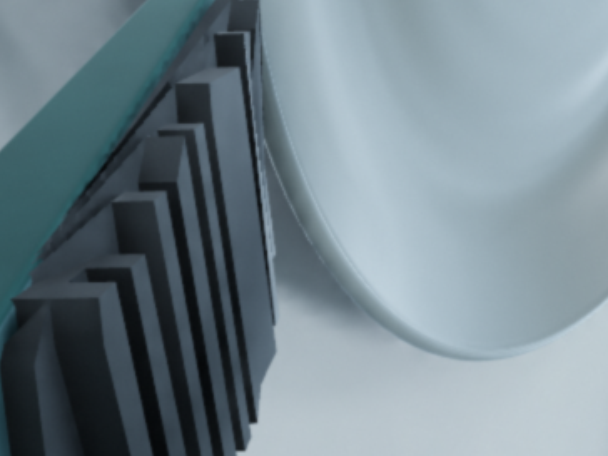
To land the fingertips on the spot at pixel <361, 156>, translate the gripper 0.5 inches to the left, 1.1 inches down and 2.0 inches forward.
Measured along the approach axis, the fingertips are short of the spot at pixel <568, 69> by 4.1 inches.
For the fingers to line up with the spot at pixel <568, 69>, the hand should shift 0.8 inches to the right.
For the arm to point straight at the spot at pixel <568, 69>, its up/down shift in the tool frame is 1.5 inches down.
